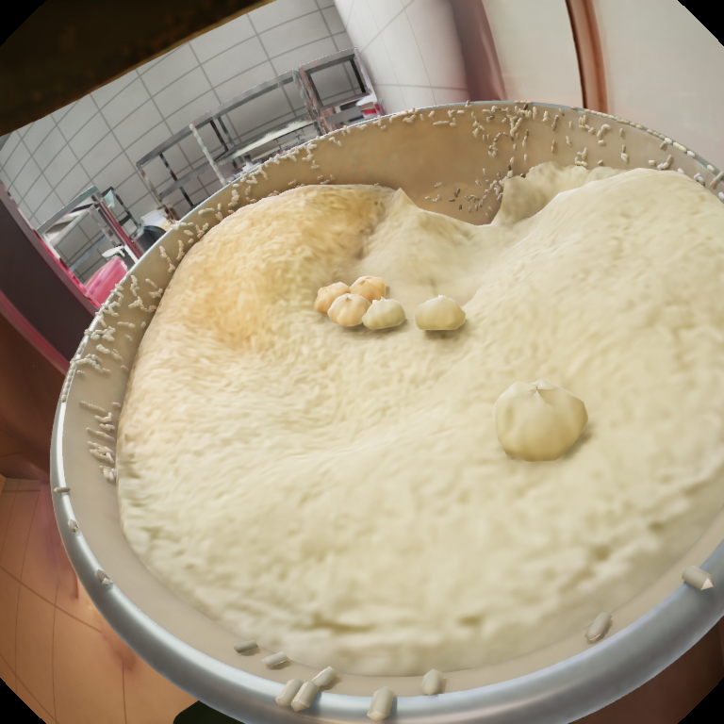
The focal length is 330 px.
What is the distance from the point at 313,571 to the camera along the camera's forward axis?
0.064 meters

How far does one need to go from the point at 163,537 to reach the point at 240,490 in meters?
0.031

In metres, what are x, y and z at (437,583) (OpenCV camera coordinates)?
(0.014, 0.041, 0.051)

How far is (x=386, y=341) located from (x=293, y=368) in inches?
2.26

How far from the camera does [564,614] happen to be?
0.033m

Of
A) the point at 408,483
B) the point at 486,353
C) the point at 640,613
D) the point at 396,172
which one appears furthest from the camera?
the point at 396,172

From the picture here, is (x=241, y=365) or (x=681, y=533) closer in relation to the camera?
(x=681, y=533)

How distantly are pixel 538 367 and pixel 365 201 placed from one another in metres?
0.225

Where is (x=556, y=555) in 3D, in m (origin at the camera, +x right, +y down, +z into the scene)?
(0.035, 0.035, 0.045)

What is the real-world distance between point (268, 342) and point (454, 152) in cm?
22.3

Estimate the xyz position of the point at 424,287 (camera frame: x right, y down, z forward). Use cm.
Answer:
(4.1, -4.8, 21.0)

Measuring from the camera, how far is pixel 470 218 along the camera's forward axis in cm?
26.1

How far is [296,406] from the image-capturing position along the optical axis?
0.165 metres

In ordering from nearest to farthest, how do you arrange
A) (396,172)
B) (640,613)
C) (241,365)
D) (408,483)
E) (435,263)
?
1. (640,613)
2. (408,483)
3. (241,365)
4. (435,263)
5. (396,172)

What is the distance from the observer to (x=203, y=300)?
209mm

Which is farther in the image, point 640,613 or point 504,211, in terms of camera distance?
point 504,211

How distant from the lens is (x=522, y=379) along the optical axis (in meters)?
0.102

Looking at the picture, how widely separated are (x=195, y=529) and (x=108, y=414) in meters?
0.094

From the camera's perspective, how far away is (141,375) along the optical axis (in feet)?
0.515

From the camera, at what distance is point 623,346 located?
0.226 ft

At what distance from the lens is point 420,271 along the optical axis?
21.3 centimetres

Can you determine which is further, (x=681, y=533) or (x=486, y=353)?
(x=486, y=353)

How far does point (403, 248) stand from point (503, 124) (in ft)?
0.454
